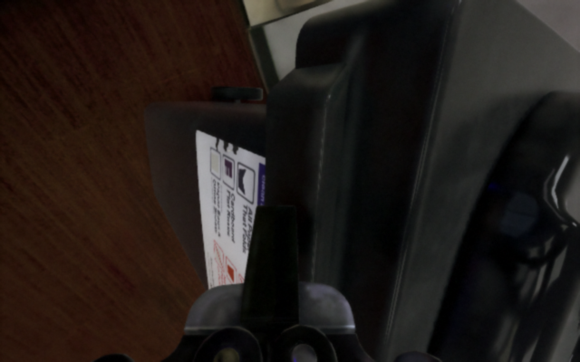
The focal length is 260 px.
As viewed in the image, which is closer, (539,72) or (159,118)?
(539,72)

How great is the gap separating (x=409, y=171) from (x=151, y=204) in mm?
1064

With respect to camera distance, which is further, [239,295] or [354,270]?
[354,270]

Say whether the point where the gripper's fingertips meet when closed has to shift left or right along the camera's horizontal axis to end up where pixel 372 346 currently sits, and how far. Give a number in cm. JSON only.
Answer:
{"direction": "right", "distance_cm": 3.2}

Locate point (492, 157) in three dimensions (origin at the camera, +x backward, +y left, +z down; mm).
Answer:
(-92, -73, -8)

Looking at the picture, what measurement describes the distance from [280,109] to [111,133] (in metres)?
0.959

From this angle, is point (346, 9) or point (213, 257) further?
point (213, 257)

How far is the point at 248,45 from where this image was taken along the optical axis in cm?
102.9

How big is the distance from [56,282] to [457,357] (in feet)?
3.836

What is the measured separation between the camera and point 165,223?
1.021m

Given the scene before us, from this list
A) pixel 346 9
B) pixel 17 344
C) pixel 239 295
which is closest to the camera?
pixel 239 295

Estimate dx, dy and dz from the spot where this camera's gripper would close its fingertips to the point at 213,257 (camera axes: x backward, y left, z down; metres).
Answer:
(-0.320, 0.118, 0.106)

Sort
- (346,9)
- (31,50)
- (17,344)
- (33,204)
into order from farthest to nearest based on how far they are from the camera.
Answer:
(17,344)
(33,204)
(31,50)
(346,9)

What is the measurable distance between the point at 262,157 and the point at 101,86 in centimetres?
83.5

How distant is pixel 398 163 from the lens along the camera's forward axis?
0.069 metres

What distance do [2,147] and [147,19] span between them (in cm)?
54.9

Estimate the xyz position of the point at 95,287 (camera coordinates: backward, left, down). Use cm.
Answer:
(-93.3, 70.7, 38.7)

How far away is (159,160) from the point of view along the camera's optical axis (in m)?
0.710

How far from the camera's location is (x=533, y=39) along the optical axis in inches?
3.34

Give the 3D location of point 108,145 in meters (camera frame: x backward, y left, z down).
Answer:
(-0.842, 0.597, -0.118)

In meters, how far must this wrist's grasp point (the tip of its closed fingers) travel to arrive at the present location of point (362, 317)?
0.043

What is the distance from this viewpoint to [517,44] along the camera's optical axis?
7.8cm

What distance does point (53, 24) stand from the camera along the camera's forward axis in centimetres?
69.8

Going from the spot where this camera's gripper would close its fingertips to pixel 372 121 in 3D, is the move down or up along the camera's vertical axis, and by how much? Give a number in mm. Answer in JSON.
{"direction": "up", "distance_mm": 32}

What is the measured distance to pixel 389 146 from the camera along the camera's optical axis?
70 millimetres

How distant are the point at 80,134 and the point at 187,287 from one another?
2.445 feet

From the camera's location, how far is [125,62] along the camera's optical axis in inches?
31.95
